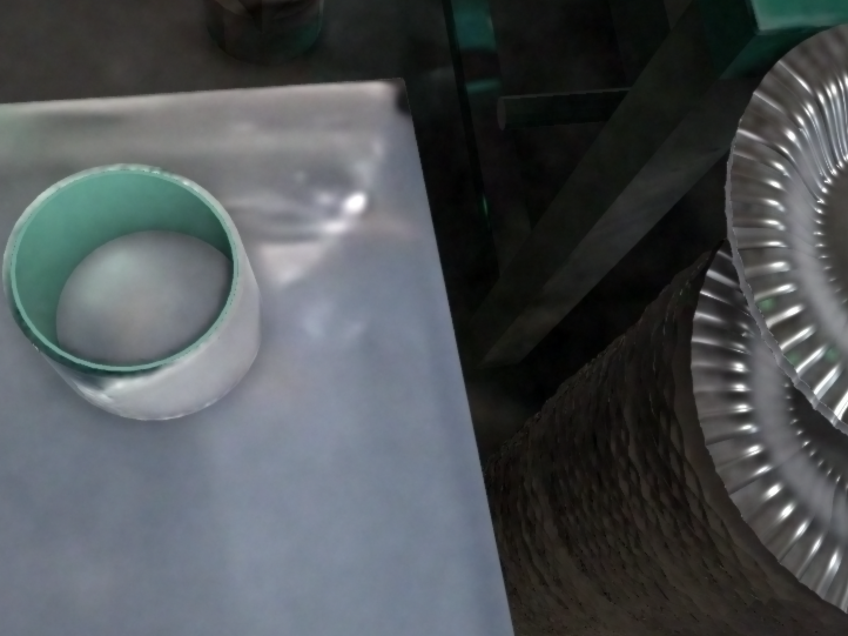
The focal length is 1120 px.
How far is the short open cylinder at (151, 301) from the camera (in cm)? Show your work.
Actual span ≈ 9.5 cm
Opposite edges: (49, 187), (230, 390)
Span in pixels = sqrt((230 - 49)^2 + (390 - 187)^2) = 272 px
Depth = focal length * actual span / span in pixels = 1120 * 9.5 / 272 = 39.1 cm
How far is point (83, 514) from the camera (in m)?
0.384
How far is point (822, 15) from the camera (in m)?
0.526
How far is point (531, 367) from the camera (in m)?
1.232
